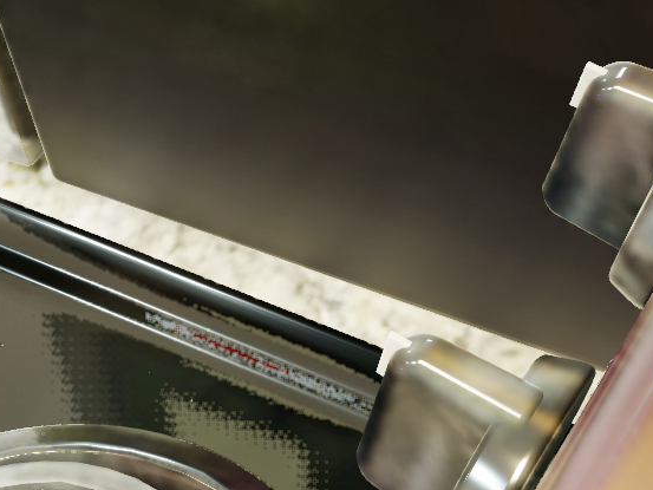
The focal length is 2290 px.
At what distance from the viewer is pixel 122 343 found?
694mm

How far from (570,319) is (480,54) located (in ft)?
0.378

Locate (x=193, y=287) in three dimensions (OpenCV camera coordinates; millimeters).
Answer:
(-40, 13, 695)

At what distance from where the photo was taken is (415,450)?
14.79 inches

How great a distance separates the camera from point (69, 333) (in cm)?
69.9

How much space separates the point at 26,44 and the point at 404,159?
0.140m

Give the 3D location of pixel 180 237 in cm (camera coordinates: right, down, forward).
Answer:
(-5.0, -0.2, 78.9)

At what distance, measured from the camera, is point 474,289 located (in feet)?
2.385

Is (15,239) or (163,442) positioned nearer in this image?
(163,442)

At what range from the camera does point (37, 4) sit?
0.725m

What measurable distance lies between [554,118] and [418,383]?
286 mm

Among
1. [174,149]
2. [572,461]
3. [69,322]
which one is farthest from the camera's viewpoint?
[174,149]

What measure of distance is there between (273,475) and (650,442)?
36.2cm

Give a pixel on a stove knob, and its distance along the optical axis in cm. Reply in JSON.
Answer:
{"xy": [437, 426], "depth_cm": 36.7}

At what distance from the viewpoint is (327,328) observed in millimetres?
680

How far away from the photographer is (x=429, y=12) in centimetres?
62.9

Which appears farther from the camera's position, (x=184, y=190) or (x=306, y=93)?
(x=184, y=190)

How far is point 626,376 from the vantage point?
0.312 metres
